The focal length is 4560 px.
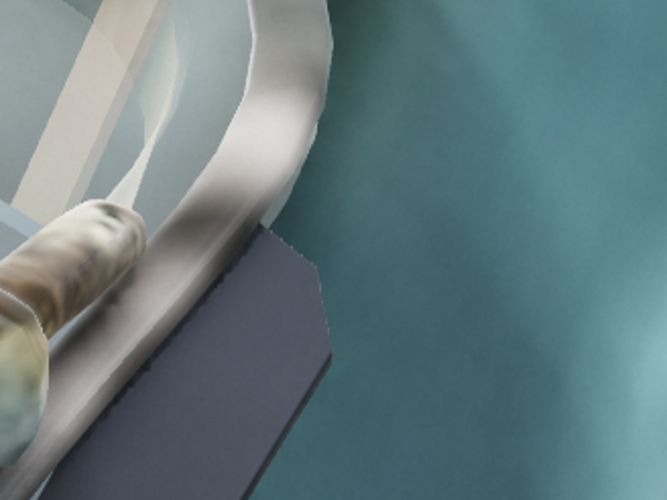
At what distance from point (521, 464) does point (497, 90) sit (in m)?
0.048

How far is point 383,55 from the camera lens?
571mm

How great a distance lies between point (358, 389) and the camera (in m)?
0.567

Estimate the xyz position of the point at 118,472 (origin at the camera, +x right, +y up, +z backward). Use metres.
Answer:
(-0.021, -0.022, -0.450)

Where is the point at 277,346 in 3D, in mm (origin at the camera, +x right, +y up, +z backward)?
(-6, -10, -468)

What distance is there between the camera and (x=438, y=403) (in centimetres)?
55.8

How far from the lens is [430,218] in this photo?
565 mm

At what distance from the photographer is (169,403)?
45.9 centimetres

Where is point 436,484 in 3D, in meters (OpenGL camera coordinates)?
(0.012, -0.028, -0.553)

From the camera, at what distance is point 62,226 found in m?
0.464

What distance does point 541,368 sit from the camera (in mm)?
545

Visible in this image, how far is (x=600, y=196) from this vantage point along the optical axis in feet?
1.780

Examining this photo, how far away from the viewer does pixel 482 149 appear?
22.03 inches
